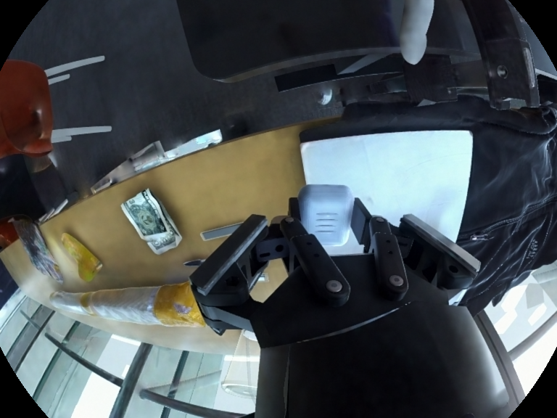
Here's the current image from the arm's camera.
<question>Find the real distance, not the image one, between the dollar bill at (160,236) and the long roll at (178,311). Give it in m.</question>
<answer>Around 0.110 m, point to point.</answer>
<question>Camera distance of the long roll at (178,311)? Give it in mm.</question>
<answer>I'd estimate 257 mm.</answer>
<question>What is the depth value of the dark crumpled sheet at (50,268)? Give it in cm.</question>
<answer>Estimated at 36.5 cm.</answer>
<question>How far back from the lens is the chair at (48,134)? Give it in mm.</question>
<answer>Around 482 mm.</answer>
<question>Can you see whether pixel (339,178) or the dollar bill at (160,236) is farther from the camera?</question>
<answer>Looks like the dollar bill at (160,236).</answer>
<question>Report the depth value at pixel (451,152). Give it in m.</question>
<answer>Pixel (451,152) sits about 0.172 m away.</answer>
